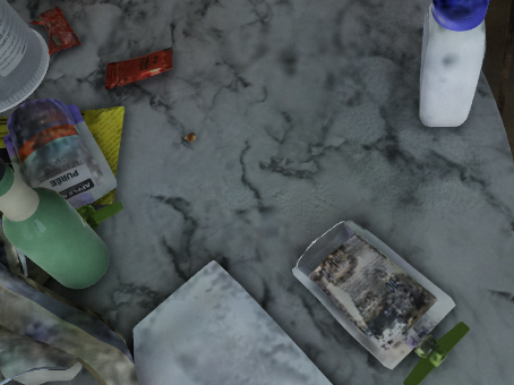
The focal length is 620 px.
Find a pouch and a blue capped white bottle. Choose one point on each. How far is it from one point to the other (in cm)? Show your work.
Pouch: at (345, 276), depth ~ 48.0 cm
Blue capped white bottle: at (443, 80), depth ~ 47.7 cm
Difference in the image plane ~ 16.9 cm
Depth difference = 48.0 - 47.7 = 0.3 cm
Straight-line distance = sqrt(difference in the image plane**2 + depth difference**2) = sqrt(16.9**2 + 0.3**2) = 16.9 cm
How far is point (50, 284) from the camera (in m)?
0.531
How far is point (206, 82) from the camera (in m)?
0.607
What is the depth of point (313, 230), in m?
0.524
